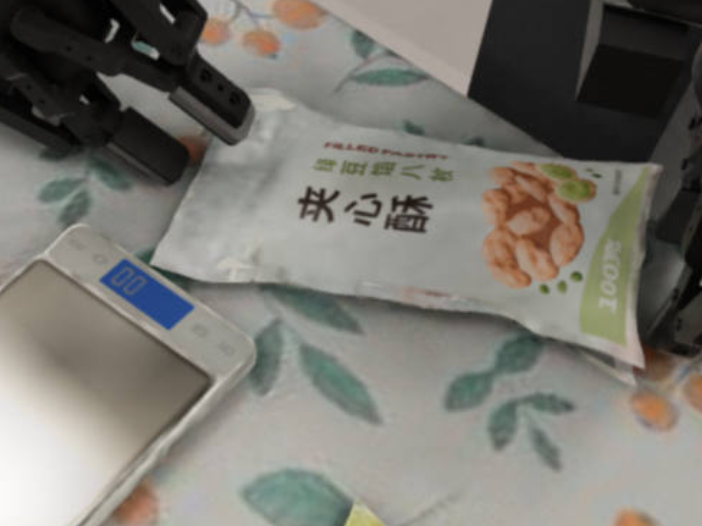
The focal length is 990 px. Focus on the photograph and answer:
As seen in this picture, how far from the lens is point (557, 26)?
2.083 feet

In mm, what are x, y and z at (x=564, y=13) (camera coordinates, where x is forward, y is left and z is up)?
(624, -133, 156)

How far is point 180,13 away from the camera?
39.0 centimetres

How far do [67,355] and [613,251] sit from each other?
0.230m

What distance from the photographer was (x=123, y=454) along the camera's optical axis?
376mm

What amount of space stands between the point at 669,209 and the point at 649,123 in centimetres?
19.9

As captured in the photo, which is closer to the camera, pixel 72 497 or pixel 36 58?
pixel 72 497

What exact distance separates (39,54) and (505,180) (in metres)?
0.206

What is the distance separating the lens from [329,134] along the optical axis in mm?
472

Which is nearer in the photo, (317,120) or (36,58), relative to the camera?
(36,58)

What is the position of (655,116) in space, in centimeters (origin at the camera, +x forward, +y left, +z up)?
(30.8, -9.3, 4.5)

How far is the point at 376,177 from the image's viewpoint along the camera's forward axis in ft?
1.451

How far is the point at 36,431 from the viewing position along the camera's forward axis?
14.88 inches

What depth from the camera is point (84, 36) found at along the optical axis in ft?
1.269

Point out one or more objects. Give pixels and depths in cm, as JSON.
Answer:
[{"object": "white snack bag", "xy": [562, 263], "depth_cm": 41.8}, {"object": "kitchen scale", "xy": [72, 401], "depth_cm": 38.6}]

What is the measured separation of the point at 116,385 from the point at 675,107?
38.9cm

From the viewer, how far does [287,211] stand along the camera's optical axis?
1.440ft

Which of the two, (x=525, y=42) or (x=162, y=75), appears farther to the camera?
(x=525, y=42)
